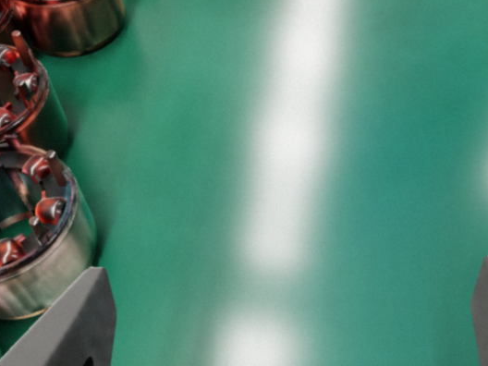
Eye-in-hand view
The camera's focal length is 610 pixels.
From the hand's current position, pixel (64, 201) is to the left.
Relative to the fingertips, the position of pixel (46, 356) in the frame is lower.
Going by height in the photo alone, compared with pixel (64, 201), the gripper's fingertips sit lower.
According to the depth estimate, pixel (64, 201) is 186 mm from the camera.
